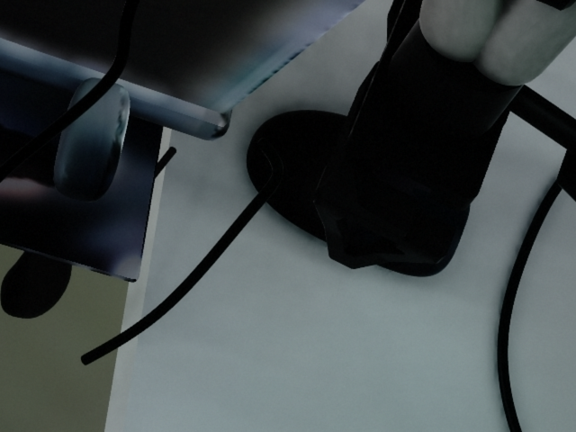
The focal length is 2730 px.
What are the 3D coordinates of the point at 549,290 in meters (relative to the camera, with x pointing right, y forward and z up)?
(0.134, 1.402, -0.038)

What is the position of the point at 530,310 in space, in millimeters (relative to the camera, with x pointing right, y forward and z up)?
(123, 1392, -48)

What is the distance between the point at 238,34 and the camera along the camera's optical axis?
107.8 centimetres

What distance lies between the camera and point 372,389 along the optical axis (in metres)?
1.336

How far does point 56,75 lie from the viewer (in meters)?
1.163

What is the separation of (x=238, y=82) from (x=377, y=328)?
0.831 feet

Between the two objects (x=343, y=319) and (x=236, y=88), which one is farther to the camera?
(x=343, y=319)

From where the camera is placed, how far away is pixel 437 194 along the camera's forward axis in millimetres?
1258

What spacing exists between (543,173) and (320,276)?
152mm

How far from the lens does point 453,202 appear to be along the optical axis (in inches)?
49.56

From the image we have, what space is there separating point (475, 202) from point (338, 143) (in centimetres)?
15.3

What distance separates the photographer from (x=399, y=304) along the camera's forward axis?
1363 millimetres

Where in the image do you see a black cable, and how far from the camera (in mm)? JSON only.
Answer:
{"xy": [513, 284], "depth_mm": 1387}

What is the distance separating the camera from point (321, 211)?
1.276 metres

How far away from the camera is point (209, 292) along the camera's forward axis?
1.323 m

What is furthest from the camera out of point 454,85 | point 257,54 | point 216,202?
point 216,202

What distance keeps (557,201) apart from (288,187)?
0.164 meters

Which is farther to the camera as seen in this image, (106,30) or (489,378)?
(489,378)
